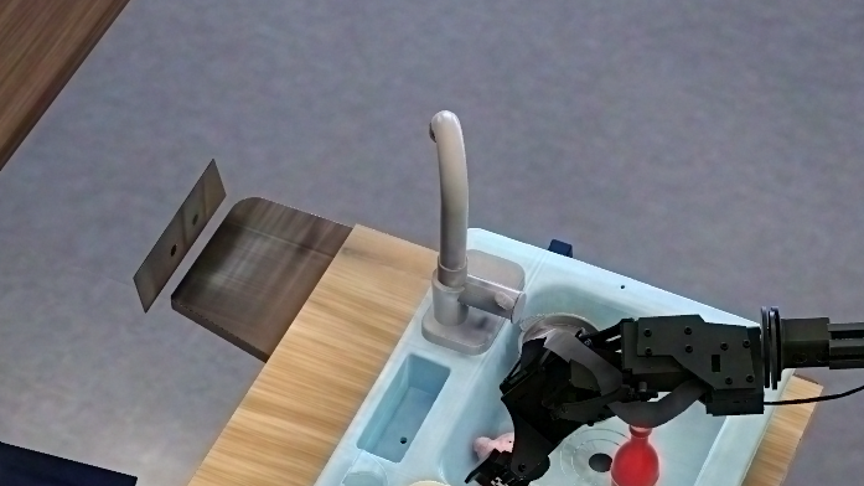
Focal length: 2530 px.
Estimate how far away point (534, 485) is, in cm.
181.9
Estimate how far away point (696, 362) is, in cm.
148.7
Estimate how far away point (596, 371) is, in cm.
152.4
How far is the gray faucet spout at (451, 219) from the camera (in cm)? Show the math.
True size ≈ 12.7 cm
Edge pixels: (446, 110), (455, 287)
Size in the image = √((455 - 446)² + (287 - 110)²) = 177 px
Distance from the camera = focal length · true size / size in the image = 2530 · 12.7 / 177 = 181.5 cm
